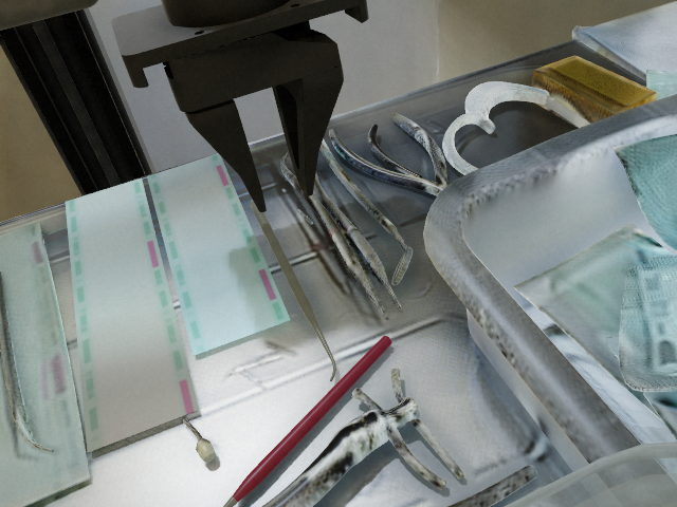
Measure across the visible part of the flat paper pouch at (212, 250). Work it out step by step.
Real size ≈ 5.0 cm
Opposite edges: (170, 266), (254, 235)
Size in pixels = sqrt((254 - 170)^2 + (266 - 235)^2) = 90 px
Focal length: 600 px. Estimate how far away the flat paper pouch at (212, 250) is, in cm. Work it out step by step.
Depth = focal length * real size / size in pixels = 600 * 5.0 / 90 = 33.3 cm
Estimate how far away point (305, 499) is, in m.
0.226
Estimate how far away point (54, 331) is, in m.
0.309
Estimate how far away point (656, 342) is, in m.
0.214
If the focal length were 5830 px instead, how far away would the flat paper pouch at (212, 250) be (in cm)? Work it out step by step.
Depth = focal length * real size / size in pixels = 5830 * 5.0 / 90 = 323.9 cm
